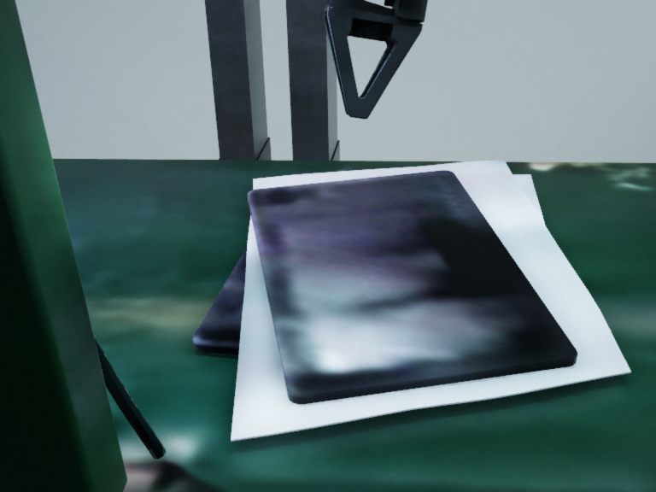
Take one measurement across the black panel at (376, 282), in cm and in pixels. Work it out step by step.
Real size ≈ 15.5 cm
Edges: (268, 298), (516, 263)
Size in the image = √((516 - 268)² + (298 - 263)²) = 250 px
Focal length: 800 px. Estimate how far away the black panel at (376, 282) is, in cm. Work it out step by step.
Depth = focal length · real size / size in the image = 800 · 15.5 / 250 = 49.6 cm
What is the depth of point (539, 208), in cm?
58.1
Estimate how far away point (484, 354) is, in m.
0.421
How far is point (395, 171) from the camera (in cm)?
62.5
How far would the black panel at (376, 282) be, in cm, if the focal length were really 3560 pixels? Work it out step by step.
Depth = focal length · real size / size in the image = 3560 · 15.5 / 250 = 220.7 cm
